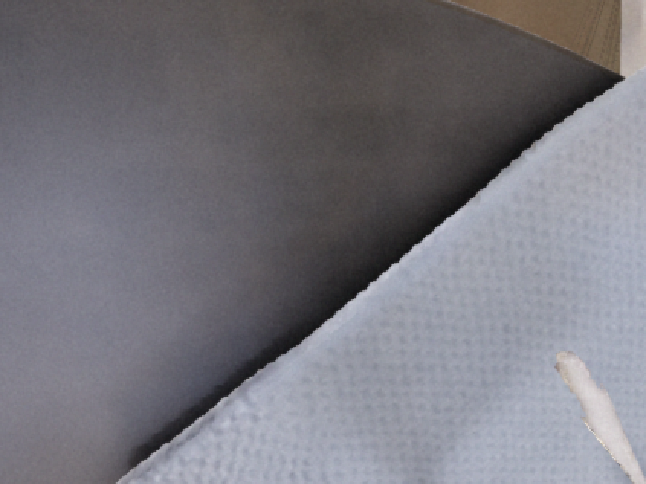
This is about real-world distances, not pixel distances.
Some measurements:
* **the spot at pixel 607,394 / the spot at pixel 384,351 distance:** 8.5 cm.
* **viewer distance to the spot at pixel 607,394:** 18.6 cm.
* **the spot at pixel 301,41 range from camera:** 15.0 cm.
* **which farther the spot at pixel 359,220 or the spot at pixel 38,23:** The spot at pixel 359,220.
